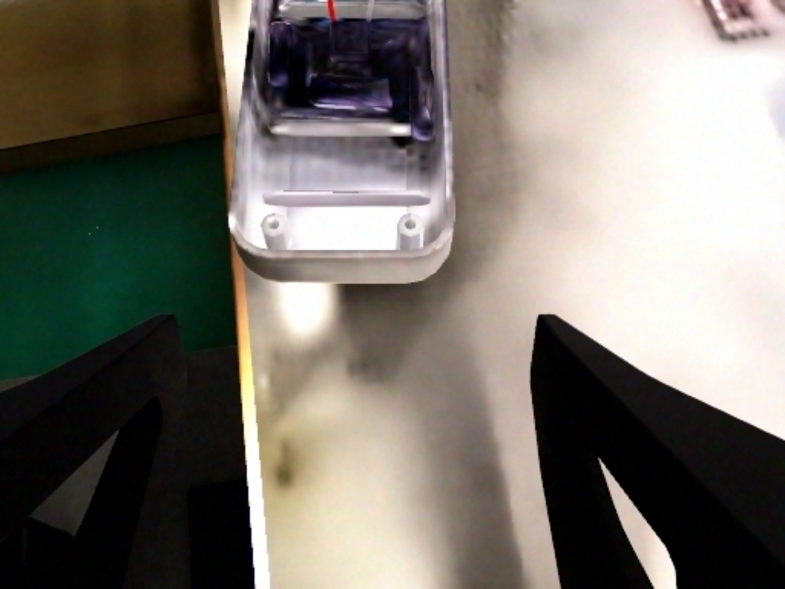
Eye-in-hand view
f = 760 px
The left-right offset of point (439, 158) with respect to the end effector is 1.6 centimetres to the right.
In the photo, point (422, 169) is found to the right of the gripper.
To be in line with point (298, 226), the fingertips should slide 1.4 centimetres to the left.
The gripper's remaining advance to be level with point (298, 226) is 3.7 centimetres.
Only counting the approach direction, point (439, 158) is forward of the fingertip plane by 4.7 centimetres.
